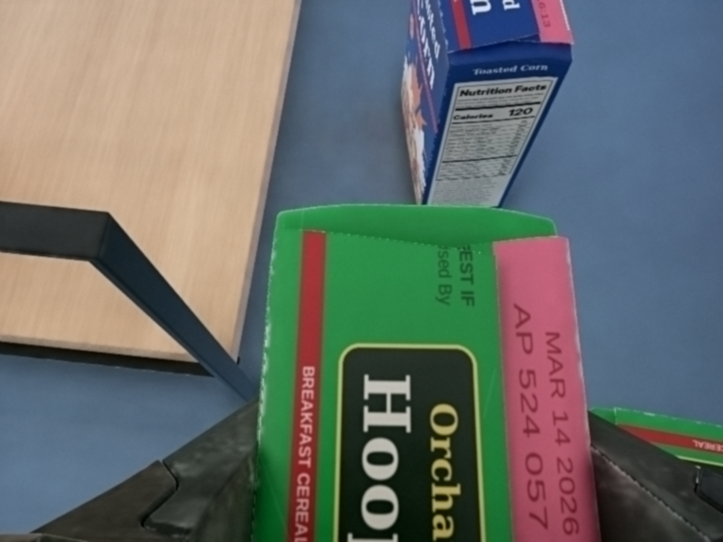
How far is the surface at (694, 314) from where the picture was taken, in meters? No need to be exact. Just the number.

0.30

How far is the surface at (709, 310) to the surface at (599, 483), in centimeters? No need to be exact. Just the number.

26

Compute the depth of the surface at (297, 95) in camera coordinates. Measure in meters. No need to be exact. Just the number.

0.35

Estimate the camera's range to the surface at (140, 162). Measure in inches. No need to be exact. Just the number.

11

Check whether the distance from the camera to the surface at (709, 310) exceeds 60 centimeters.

No

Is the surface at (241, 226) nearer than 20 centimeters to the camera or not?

No

